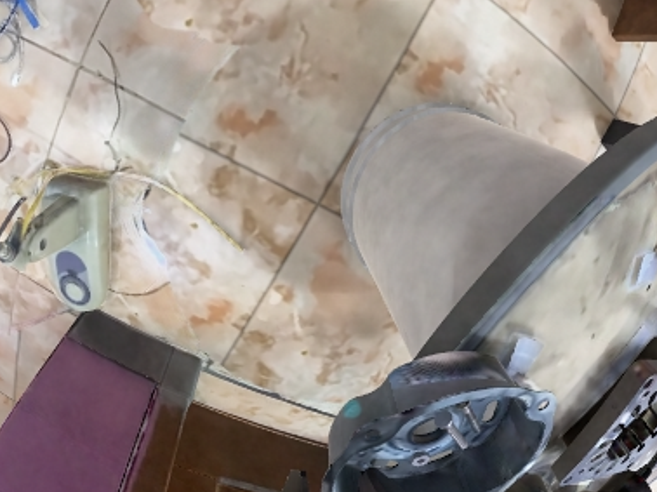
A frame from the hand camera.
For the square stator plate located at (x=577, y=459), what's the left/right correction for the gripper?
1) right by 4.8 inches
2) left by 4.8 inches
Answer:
1
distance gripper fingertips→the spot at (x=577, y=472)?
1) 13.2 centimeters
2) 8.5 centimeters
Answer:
1
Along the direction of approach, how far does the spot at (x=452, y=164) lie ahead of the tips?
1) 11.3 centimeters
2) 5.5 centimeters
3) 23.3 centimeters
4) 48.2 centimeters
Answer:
3
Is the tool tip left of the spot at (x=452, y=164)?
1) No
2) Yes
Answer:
2
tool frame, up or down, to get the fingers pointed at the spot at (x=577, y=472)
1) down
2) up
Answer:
1
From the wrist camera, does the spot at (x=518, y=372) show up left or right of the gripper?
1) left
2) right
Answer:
2
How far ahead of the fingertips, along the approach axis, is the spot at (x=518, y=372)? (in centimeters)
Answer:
1.5 centimeters
